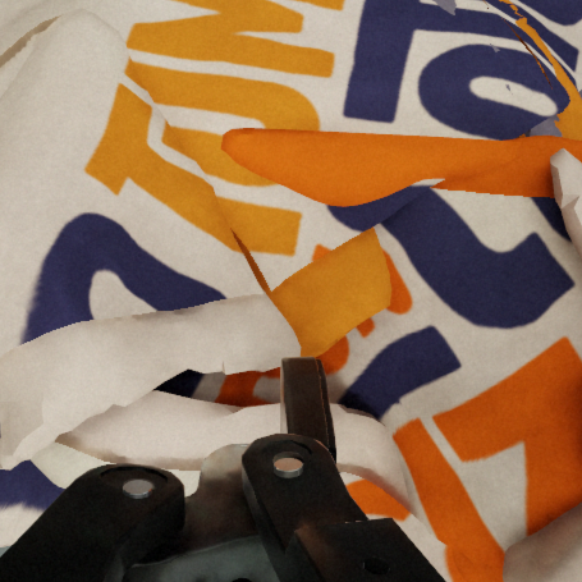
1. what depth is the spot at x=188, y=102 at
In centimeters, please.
19.1
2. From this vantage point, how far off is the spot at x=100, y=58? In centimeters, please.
18.7
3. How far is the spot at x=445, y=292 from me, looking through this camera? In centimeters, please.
17.6
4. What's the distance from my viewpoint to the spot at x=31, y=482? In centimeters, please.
18.8
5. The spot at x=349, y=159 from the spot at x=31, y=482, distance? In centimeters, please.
8.7
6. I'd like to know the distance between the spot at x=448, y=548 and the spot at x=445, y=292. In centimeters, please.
5.9
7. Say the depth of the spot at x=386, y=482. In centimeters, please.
20.3
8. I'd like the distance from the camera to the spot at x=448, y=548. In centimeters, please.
20.1
